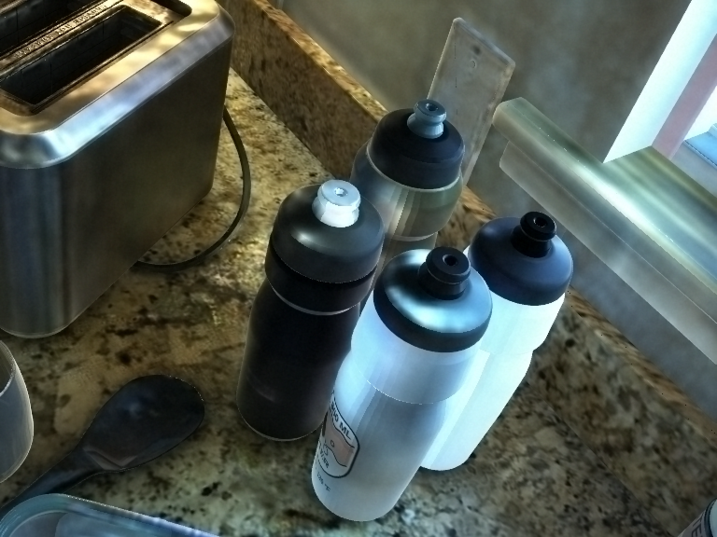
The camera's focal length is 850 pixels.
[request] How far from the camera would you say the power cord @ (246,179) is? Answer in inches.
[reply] 30.4 inches
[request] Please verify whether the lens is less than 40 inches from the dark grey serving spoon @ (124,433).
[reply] yes
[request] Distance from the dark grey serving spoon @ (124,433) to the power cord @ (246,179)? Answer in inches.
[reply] 10.4 inches
